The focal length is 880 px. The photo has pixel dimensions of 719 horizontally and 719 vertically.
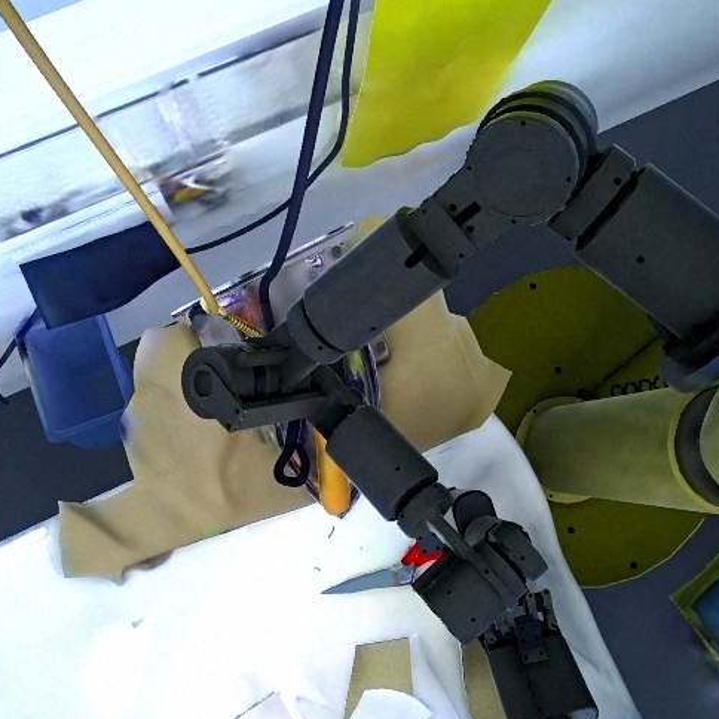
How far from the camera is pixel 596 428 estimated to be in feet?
4.053

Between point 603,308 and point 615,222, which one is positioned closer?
point 615,222

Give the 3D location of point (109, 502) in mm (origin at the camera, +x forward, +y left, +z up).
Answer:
(1103, 312, -179)

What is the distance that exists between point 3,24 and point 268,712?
817 millimetres

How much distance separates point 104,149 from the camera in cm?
58.4

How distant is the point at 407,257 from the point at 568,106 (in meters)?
0.170

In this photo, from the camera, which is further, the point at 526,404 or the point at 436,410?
the point at 526,404

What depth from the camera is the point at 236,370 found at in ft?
2.557

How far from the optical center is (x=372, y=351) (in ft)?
3.658

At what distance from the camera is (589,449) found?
1.251m

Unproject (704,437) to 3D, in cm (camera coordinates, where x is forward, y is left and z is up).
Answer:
(80.2, -31.3, -7.1)

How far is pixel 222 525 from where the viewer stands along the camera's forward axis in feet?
3.630

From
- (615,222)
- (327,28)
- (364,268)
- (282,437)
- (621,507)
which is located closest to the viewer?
(327,28)

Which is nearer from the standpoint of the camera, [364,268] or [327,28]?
[327,28]

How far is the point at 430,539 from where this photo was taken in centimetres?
100.1

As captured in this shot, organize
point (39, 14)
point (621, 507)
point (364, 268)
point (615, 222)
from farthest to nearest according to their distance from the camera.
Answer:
point (621, 507) > point (39, 14) > point (364, 268) > point (615, 222)

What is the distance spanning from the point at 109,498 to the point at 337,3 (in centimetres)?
71.3

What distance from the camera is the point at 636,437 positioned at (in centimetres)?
108.7

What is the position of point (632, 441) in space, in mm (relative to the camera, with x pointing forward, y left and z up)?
(1099, -338, -102)

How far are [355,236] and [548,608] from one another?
1.719 feet

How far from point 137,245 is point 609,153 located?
0.613 m

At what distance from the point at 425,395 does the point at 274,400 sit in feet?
1.271

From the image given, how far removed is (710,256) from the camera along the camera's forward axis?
2.206 feet
